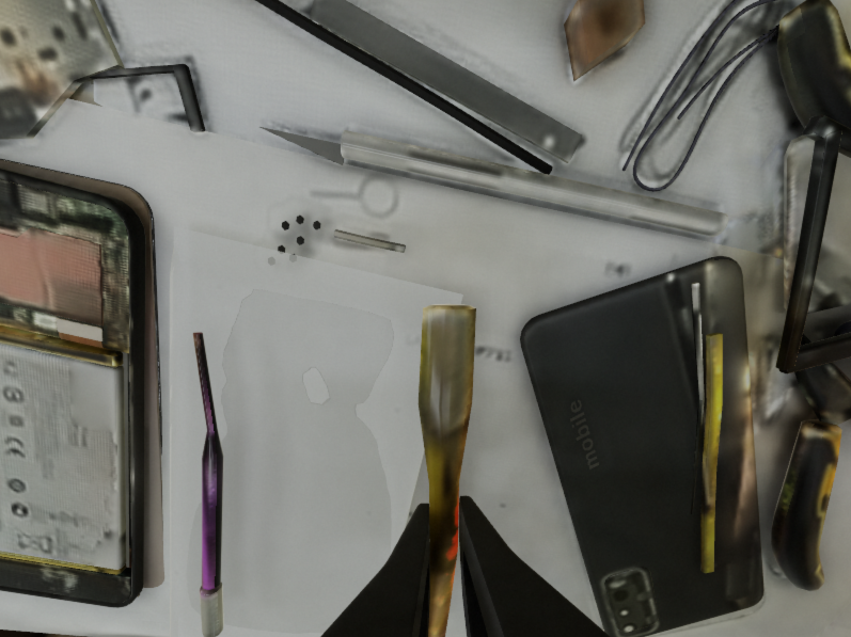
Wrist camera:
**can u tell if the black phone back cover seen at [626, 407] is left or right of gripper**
The answer is right.

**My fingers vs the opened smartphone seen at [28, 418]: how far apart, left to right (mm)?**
Best guess: 142 mm to the left.

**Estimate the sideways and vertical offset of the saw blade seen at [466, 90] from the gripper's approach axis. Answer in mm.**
Go 7 mm to the right and 117 mm up.

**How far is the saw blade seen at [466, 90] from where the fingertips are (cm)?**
Around 12.5 cm, I'd say.

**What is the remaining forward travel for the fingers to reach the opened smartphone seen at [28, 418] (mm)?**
I'd say 28 mm.

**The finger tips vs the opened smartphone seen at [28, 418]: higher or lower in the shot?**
In the shot, the finger tips appear lower than the opened smartphone seen at [28, 418].

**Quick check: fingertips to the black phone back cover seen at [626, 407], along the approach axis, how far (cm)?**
Roughly 3.3 cm.

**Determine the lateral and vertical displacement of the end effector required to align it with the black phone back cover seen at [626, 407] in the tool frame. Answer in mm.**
The in-plane displacement from the gripper axis to the black phone back cover seen at [626, 407] amounts to 68 mm to the right and 19 mm up.

